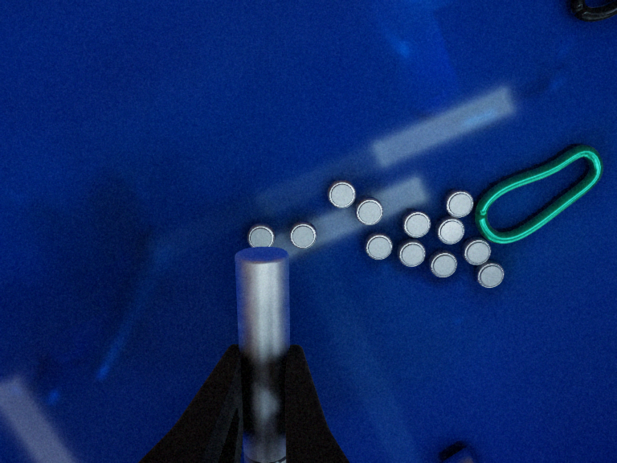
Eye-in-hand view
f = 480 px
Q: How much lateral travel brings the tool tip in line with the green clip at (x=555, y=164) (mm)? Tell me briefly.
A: 91 millimeters to the right or so.
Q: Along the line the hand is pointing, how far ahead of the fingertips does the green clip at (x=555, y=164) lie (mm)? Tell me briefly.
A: Around 58 millimeters to go.
